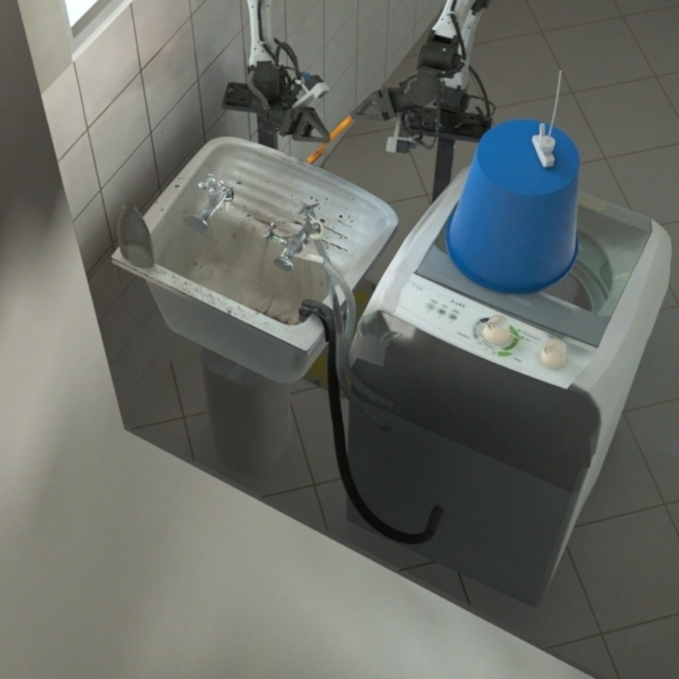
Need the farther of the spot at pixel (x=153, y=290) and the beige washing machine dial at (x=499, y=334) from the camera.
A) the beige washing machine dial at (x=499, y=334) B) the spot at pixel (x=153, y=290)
B) the spot at pixel (x=153, y=290)
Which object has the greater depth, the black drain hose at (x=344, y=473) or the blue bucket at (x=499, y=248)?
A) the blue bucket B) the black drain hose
B) the black drain hose
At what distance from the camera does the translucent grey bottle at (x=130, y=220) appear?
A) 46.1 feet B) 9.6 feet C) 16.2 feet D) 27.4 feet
B) 9.6 feet
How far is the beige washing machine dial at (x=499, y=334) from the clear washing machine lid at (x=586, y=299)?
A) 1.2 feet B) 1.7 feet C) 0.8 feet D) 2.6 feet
C) 0.8 feet
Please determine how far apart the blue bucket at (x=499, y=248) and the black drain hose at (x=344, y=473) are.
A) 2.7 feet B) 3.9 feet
A) 2.7 feet
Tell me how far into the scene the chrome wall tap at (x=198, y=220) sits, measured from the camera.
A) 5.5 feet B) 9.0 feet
B) 9.0 feet
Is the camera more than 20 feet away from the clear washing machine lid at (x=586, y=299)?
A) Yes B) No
B) No
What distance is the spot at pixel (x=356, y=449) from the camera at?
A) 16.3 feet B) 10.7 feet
B) 10.7 feet
